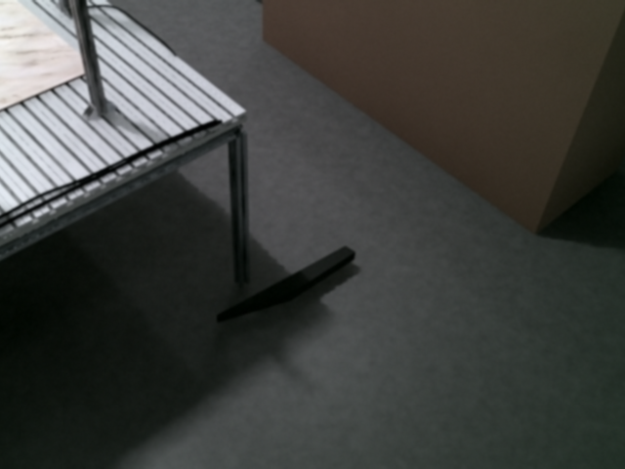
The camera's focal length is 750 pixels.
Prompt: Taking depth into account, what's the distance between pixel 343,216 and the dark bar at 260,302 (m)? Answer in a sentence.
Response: It's about 0.55 metres.

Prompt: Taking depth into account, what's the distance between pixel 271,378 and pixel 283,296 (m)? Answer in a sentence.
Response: It's about 0.27 metres.

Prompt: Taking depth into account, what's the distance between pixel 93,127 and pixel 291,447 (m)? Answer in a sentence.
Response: It's about 1.05 metres.

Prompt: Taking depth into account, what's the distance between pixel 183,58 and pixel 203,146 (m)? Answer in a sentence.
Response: It's about 1.56 metres.

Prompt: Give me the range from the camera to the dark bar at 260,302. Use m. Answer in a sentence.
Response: The camera is 2.42 metres from the dark bar at 260,302.

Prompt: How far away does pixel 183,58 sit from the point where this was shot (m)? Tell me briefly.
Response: Approximately 3.41 metres.

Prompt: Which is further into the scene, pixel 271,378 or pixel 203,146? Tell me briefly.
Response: Pixel 271,378, by depth.

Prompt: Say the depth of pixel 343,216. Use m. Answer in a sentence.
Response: It's 2.81 metres away.

